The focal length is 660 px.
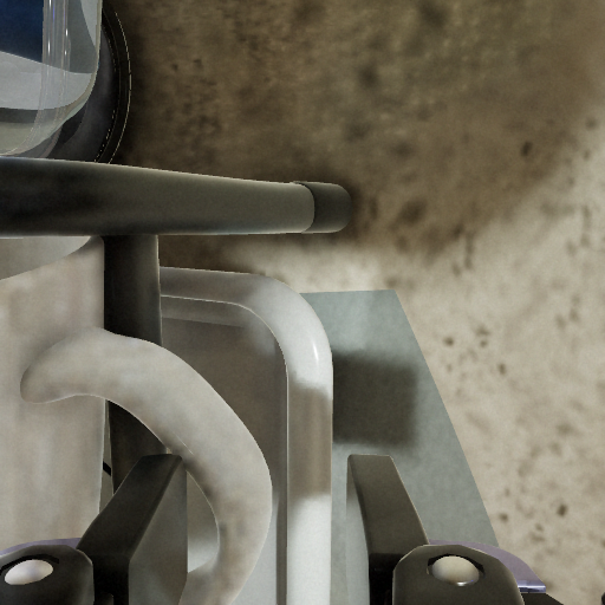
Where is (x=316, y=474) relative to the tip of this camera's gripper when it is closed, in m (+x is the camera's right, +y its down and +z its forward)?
(0.009, 0.005, 0.046)

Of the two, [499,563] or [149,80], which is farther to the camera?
[149,80]

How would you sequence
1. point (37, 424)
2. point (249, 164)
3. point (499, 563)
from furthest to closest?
point (249, 164), point (37, 424), point (499, 563)

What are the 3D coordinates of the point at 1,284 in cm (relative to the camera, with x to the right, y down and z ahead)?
(-4.5, -0.3, 9.9)

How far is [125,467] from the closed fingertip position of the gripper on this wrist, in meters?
0.041

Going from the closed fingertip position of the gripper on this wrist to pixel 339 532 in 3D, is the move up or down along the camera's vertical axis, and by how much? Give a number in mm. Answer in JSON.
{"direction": "down", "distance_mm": 40}

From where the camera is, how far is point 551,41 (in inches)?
6.64

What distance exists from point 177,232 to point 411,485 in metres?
0.113

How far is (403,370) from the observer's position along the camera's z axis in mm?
199

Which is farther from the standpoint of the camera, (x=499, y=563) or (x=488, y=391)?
(x=488, y=391)

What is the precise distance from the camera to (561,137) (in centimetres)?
17.1

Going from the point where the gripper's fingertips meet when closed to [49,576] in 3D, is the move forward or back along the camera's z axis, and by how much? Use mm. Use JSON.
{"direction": "back", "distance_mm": 48}

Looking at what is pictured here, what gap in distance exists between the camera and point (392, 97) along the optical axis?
0.622 ft

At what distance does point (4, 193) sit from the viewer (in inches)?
4.08

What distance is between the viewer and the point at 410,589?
0.060 m

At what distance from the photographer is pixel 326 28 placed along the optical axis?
0.196 m

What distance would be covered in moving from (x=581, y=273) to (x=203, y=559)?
0.462 ft

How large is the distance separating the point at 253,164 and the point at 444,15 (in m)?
0.073

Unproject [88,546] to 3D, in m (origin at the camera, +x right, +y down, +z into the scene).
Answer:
(-0.025, 0.028, 0.075)

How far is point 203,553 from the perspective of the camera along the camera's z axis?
206 millimetres

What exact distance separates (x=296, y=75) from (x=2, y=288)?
0.132 m

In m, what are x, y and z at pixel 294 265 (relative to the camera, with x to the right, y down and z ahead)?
(-0.002, -0.012, 0.212)

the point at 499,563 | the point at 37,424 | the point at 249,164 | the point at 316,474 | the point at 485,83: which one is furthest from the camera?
the point at 249,164

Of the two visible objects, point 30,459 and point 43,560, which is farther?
point 30,459

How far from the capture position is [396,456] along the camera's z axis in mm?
204

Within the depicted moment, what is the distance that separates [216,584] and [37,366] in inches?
1.88

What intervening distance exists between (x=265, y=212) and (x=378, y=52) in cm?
6.5
